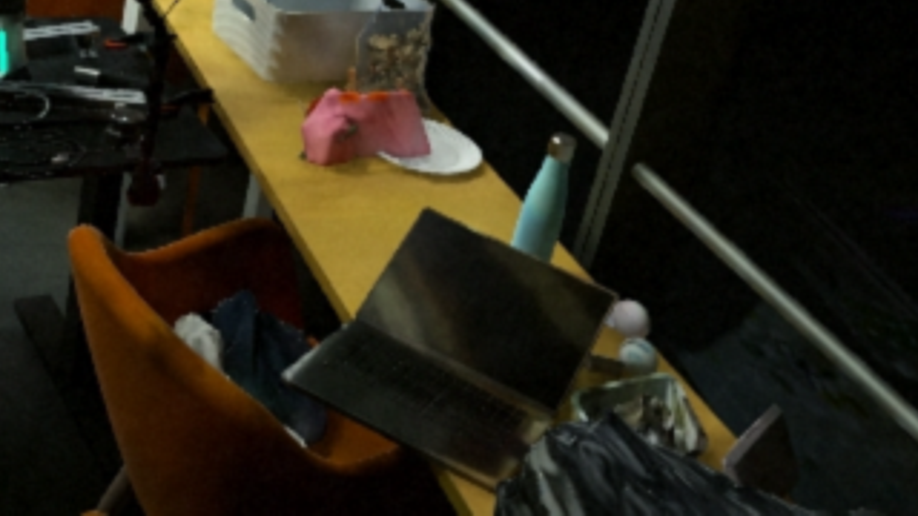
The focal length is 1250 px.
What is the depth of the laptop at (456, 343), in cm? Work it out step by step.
Physical size ≈ 32.4 cm
Edge pixels: (367, 296), (564, 400)
Size in pixels = sqrt((564 - 367)^2 + (400 - 296)^2) = 223 px
Depth = focal length * physical size / size in pixels = 1250 * 32.4 / 223 = 181.6 cm
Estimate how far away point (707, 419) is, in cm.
180.1
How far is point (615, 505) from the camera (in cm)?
138.2
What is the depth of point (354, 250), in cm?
198.0
